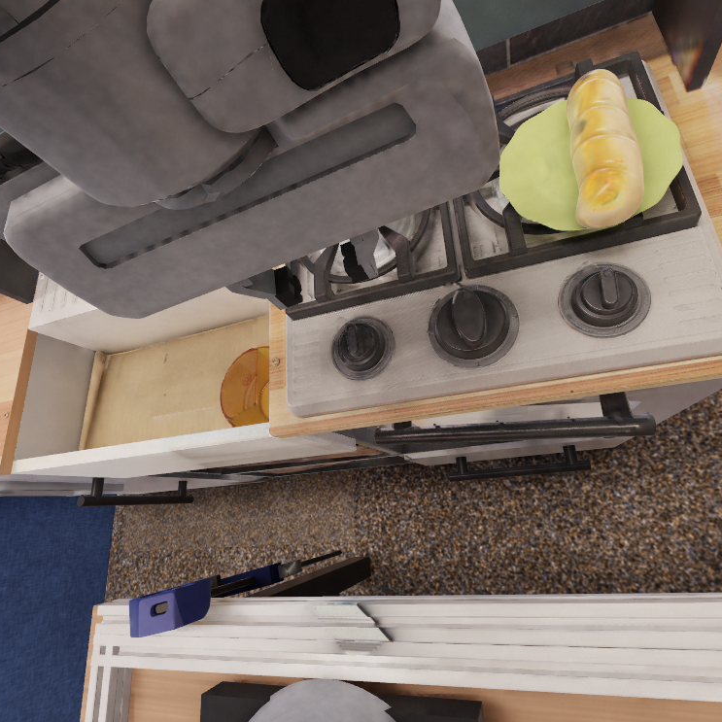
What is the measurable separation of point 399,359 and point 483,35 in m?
0.231

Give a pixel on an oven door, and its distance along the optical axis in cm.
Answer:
(571,446), 59.5 cm

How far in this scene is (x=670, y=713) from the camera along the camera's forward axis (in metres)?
0.201

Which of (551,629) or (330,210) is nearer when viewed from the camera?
(330,210)

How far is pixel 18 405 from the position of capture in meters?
0.458

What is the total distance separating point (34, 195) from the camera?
15.7 centimetres

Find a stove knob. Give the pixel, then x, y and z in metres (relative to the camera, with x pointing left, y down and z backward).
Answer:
(355, 345), at (0.004, -0.010, -0.283)

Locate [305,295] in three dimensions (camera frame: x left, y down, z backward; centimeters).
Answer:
(4.5, -5.2, -33.8)

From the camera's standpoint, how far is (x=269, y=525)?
878mm

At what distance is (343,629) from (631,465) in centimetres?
62.6

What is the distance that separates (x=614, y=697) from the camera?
0.210 metres

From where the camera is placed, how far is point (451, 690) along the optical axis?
23.6 centimetres

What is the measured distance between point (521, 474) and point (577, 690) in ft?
1.409

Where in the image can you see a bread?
(598, 141)

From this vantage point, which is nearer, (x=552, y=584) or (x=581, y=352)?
(x=581, y=352)

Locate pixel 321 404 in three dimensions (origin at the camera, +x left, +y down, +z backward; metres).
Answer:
(0.029, 0.032, -0.306)

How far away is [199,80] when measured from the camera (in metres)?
0.101

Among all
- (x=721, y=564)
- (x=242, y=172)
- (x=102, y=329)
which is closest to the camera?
(x=242, y=172)

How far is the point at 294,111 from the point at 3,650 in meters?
1.063

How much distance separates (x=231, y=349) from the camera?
0.487m
